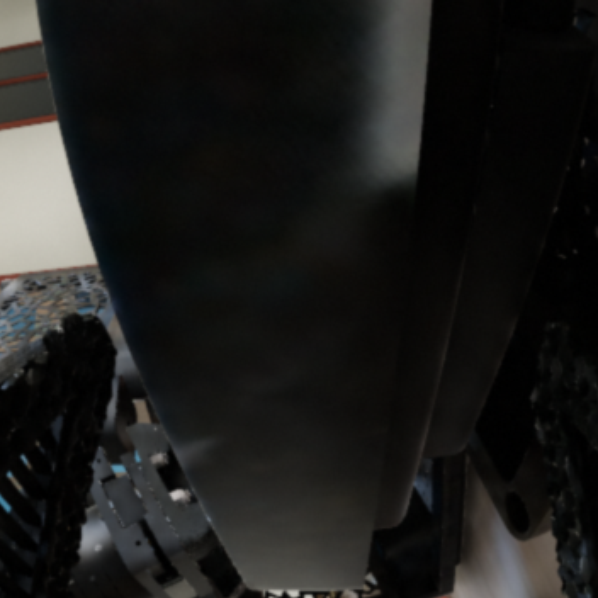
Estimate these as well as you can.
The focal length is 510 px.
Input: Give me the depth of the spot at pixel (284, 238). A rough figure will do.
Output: 3 inches.
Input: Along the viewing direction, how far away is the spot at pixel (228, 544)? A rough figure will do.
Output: 7 inches.
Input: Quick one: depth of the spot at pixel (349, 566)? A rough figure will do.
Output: 7 inches.
